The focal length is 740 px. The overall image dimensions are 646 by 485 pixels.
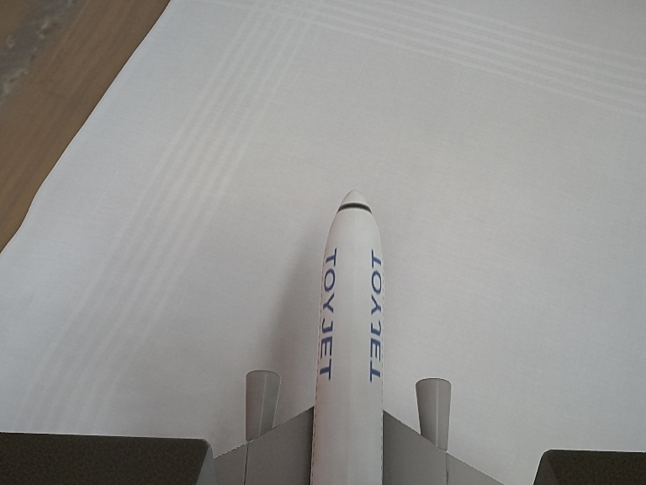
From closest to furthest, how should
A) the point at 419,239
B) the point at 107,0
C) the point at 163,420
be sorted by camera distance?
the point at 163,420 → the point at 419,239 → the point at 107,0

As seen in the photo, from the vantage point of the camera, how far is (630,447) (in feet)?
0.835

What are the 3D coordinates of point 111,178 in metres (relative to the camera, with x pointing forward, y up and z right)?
(0.301, 0.026, -0.086)

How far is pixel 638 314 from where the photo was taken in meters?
0.278

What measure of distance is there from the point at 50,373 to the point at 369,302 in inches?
5.56

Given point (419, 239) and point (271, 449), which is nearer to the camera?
point (271, 449)

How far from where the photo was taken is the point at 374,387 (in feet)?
0.520

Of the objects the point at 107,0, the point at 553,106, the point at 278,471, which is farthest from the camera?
the point at 107,0

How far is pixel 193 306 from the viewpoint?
0.275m

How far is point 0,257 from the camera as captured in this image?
0.281 metres

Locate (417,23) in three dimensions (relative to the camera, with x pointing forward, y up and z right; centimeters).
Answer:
(34.4, 10.2, 4.4)

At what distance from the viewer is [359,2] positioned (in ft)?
1.145

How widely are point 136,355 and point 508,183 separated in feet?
0.527

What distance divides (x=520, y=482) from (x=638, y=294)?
0.088 metres

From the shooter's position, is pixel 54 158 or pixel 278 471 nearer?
pixel 278 471

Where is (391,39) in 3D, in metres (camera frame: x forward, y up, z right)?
(0.339, 0.093, 0.031)

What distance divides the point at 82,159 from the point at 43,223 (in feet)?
0.106

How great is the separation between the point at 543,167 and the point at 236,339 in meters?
0.144

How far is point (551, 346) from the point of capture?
271 millimetres

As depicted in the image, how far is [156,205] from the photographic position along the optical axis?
295 millimetres

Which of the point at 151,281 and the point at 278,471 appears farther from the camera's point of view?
the point at 151,281

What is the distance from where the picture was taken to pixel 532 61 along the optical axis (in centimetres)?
33.5

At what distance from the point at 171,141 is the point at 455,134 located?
120mm
